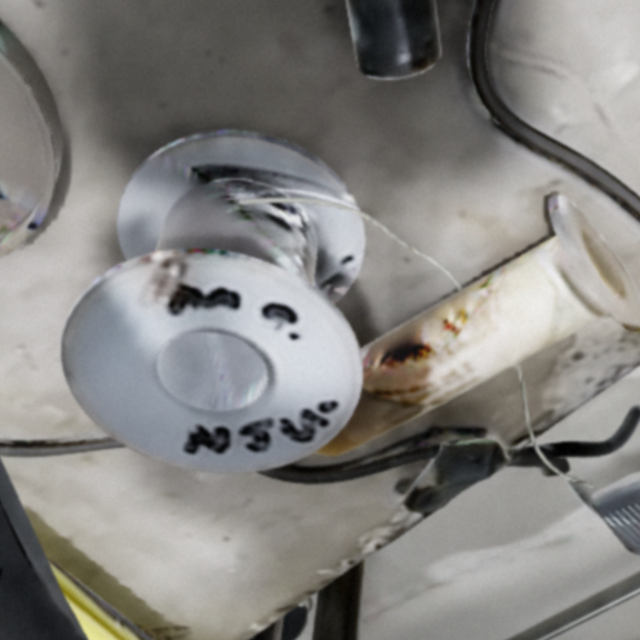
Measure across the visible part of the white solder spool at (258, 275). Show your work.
True size ≈ 6.5 cm
Opposite edges: (117, 441), (341, 179)
Size in the image = sqrt((341 - 117)^2 + (441 - 179)^2) = 345 px
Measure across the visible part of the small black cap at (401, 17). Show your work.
True size ≈ 1.4 cm
Opposite edges: (350, 26), (436, 11)
Size in the image = sqrt((436 - 350)^2 + (26 - 11)^2) = 87 px
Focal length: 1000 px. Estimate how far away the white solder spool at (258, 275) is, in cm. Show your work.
Distance = focal length * true size / size in the image = 1000 * 6.5 / 345 = 18.8 cm
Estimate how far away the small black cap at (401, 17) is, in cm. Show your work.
Distance = focal length * true size / size in the image = 1000 * 1.4 / 87 = 16.1 cm
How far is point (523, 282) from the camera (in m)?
0.19
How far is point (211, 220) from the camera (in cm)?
18.3
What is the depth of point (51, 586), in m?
0.13
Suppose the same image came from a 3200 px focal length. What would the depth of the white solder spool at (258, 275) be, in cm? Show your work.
Distance = focal length * true size / size in the image = 3200 * 6.5 / 345 = 60.3 cm
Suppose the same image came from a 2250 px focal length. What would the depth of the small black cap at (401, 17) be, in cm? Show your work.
Distance = focal length * true size / size in the image = 2250 * 1.4 / 87 = 36.2 cm
